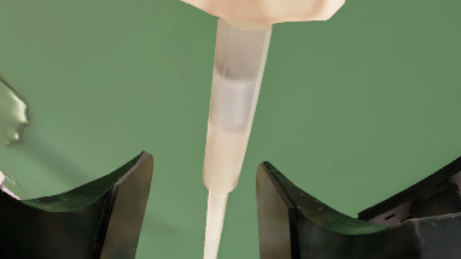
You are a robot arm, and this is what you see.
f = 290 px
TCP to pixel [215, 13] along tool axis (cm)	6.6
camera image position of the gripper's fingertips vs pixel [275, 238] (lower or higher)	higher
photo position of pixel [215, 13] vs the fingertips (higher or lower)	higher
